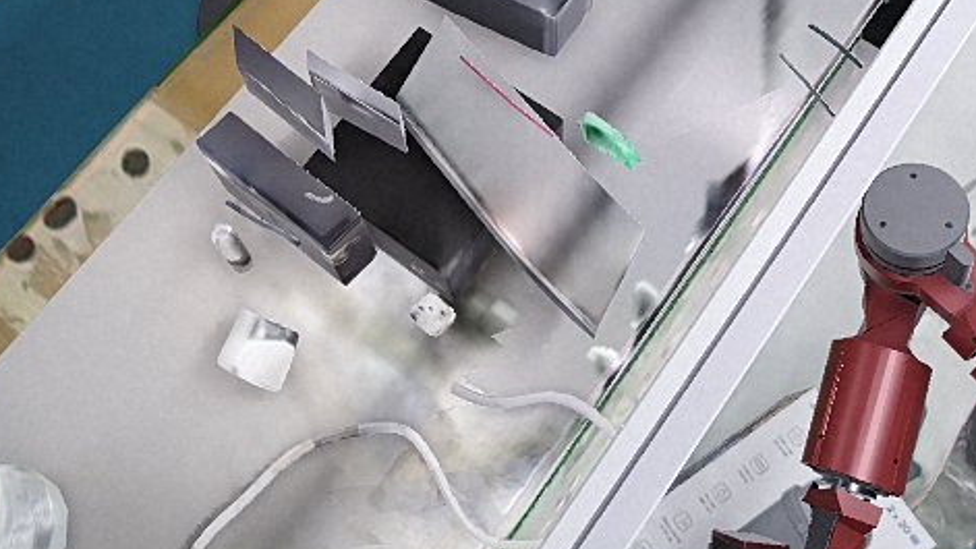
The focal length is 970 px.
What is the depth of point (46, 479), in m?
0.718
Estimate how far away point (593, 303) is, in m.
0.668
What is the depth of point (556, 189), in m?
0.695
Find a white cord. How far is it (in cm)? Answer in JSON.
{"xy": [413, 438], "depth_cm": 72.5}
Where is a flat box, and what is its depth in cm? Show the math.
Pixel: (456, 117)
Opposite edges: (414, 67), (620, 287)
Apparent span = √((620 − 414)² + (287 − 67)²) = 301 px
Real span ≈ 22.2 cm
Depth = focal length × real span / apparent span = 970 × 22.2 / 301 = 71.5 cm
